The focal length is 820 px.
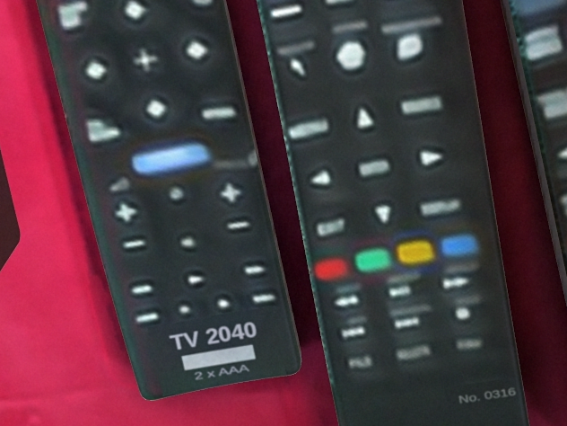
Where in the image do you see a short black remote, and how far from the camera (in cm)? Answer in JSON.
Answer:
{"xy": [195, 135], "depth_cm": 19.5}

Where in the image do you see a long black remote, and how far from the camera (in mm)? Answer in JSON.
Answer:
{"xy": [417, 245], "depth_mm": 192}

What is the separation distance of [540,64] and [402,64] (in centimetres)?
3.1

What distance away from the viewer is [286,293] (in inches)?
8.02

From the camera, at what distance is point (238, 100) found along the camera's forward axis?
19.2 centimetres

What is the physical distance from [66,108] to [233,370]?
7.6cm

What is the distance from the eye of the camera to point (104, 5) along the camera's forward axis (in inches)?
7.47

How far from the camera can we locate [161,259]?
20.3 cm

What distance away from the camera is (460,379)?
0.198 meters

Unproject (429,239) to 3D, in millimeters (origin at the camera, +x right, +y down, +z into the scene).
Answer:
(34, 6, 192)

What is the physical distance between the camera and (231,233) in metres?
0.199

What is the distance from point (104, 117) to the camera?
196mm

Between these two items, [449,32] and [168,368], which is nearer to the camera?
[449,32]

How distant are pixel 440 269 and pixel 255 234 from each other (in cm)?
4.5

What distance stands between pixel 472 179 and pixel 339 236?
0.111 feet

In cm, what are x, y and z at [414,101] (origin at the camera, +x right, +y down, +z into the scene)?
(3.0, -2.5, 18.5)

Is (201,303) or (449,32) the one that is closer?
(449,32)

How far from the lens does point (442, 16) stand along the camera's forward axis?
181 mm
